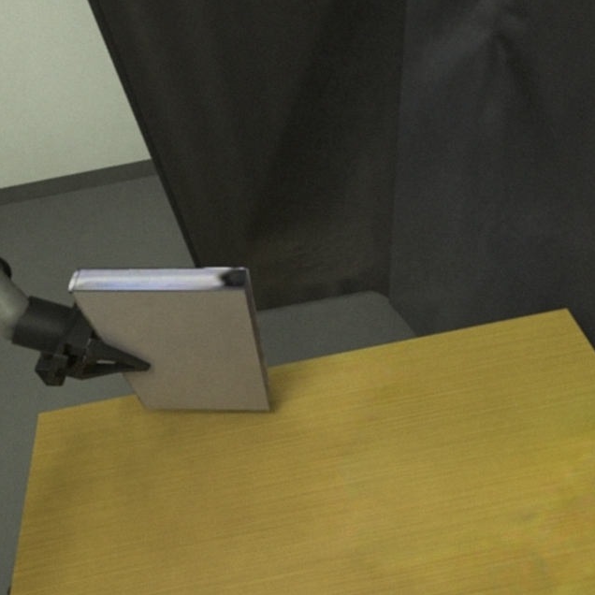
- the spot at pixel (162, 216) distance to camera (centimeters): 210
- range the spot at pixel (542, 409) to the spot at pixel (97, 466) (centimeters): 59
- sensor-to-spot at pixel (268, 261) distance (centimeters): 151
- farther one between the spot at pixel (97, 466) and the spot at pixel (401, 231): spot at pixel (401, 231)
